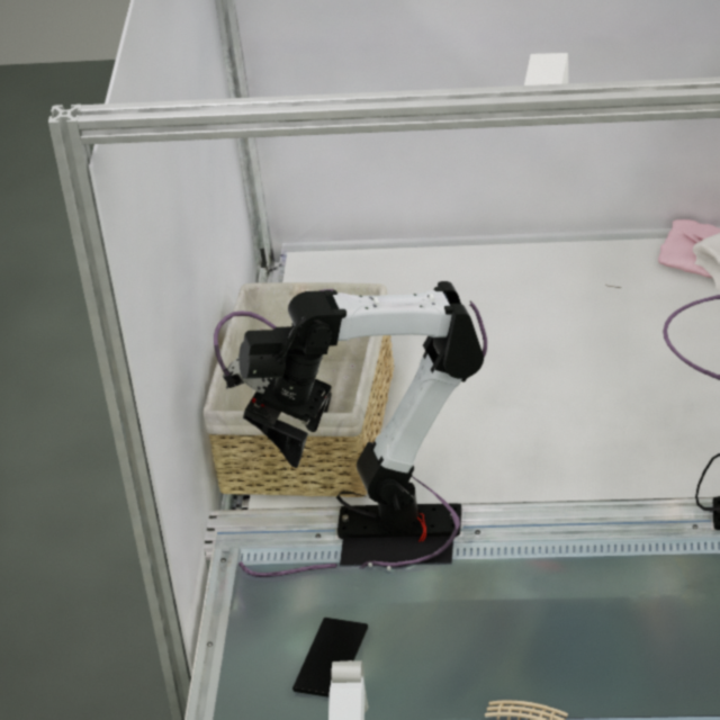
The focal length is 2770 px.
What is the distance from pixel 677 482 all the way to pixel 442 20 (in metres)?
0.92

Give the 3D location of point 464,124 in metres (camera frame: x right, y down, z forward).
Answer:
(0.138, -0.312, 3.673)

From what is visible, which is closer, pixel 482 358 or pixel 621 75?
pixel 482 358

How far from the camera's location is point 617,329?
190.42 inches

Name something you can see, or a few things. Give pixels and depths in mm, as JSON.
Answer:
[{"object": "black rectangular slab", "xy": [331, 633], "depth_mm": 4304}]

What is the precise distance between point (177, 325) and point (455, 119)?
0.83 metres

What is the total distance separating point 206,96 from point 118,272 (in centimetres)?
83.4

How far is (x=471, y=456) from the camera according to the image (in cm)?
461.7

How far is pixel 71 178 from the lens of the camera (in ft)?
12.43

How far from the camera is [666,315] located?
15.918 ft

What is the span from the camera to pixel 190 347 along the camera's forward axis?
4.45m

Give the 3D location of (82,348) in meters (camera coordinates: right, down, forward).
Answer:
(-0.619, -0.026, 6.182)

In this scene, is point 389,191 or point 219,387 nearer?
point 219,387

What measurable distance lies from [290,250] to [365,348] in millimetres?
412

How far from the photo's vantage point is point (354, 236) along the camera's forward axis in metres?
5.13

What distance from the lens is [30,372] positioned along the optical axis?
20.118 ft

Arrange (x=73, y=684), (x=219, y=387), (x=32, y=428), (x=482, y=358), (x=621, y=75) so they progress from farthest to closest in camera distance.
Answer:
(x=32, y=428) → (x=73, y=684) → (x=621, y=75) → (x=219, y=387) → (x=482, y=358)

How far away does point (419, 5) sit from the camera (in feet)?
15.75
